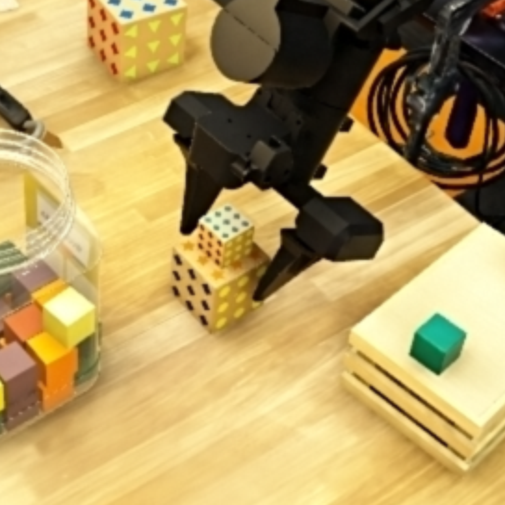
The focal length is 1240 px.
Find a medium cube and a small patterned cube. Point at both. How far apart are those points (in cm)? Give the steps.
Medium cube: pixel (223, 292), depth ≈ 90.3 cm
Small patterned cube: pixel (233, 229), depth ≈ 89.7 cm
Difference in the image plane ≈ 4.7 cm
Depth difference = 90.3 - 89.7 = 0.6 cm
Straight-line distance = √(difference in the image plane² + depth difference²) = √(4.7² + 0.6²) = 4.7 cm
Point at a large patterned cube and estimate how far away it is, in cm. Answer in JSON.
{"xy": [138, 19], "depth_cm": 111.3}
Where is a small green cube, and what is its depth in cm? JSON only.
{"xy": [433, 346], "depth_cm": 82.4}
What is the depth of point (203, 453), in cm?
85.0
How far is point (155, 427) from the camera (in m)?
0.86
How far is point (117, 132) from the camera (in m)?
1.10
